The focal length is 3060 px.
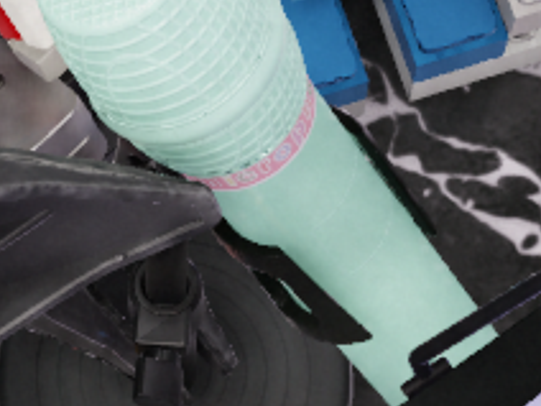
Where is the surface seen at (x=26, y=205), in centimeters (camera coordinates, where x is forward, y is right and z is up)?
(62.2, -5.0, -0.1)

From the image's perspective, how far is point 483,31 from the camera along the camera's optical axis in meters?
0.994

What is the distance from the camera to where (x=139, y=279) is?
2.825 feet

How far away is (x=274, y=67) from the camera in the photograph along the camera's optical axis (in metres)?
0.639

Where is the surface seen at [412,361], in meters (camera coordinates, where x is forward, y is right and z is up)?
(0.556, 0.026, -0.029)

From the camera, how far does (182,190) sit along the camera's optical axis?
628 millimetres

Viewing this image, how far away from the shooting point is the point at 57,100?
808mm

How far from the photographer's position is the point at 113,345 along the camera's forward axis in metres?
0.919

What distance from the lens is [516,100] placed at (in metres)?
1.034

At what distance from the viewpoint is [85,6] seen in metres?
0.617

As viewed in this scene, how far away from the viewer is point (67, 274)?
25.19 inches

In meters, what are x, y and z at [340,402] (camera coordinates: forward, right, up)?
(0.989, 0.022, -0.064)
